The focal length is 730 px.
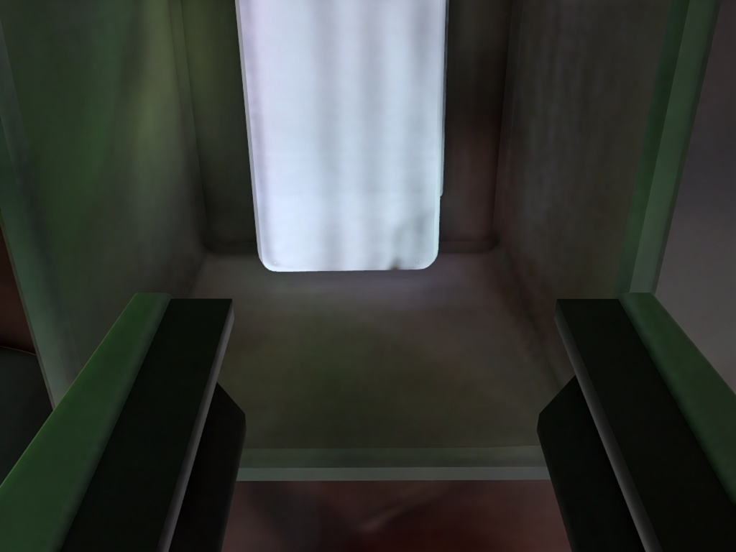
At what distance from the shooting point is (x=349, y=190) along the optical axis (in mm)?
252

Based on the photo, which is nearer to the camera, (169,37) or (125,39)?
(125,39)

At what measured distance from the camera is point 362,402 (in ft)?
0.76

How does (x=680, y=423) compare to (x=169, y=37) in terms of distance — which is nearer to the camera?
(x=680, y=423)

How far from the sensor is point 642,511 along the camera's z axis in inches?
2.41

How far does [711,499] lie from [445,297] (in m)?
0.21

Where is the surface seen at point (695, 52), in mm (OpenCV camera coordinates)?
(69, -47, 155)

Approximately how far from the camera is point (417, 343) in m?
0.25

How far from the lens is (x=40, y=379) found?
324mm

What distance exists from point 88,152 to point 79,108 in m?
0.01

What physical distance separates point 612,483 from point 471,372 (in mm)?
163

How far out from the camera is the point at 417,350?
0.25 meters

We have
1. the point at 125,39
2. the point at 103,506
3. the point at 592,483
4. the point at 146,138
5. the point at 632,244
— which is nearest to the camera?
the point at 103,506

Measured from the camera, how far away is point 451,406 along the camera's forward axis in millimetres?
230

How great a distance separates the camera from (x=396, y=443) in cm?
21.8

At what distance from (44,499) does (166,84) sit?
0.696 ft

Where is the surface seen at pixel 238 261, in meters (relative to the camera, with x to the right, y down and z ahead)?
(-0.052, -0.006, 0.292)

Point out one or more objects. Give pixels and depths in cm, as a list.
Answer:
- white block (366,171): 24.8 cm
